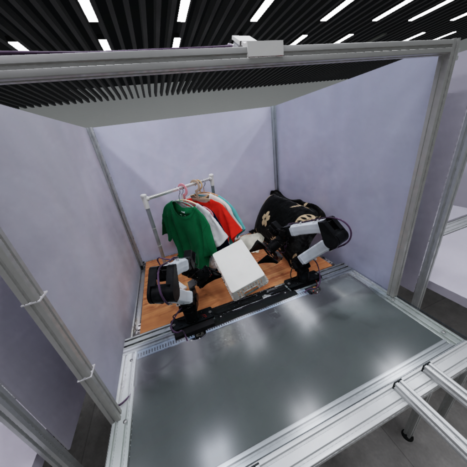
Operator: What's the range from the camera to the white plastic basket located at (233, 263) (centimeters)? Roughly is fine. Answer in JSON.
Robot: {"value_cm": 111}
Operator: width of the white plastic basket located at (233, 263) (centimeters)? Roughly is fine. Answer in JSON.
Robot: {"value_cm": 20}
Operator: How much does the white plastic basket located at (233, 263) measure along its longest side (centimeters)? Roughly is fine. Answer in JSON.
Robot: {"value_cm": 29}
